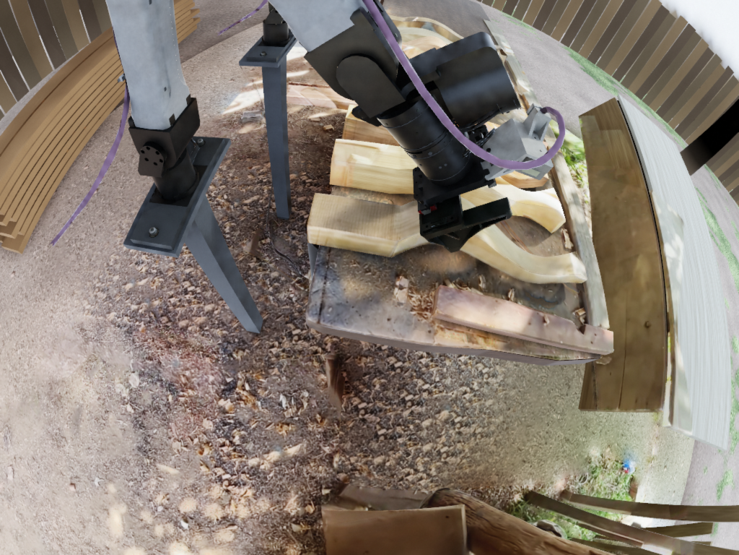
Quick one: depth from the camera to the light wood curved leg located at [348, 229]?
15.4 in.

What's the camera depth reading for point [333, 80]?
8.6 in.

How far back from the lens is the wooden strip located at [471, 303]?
16.0 in.

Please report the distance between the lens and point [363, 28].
6.9 in.

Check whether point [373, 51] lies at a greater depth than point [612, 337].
No.

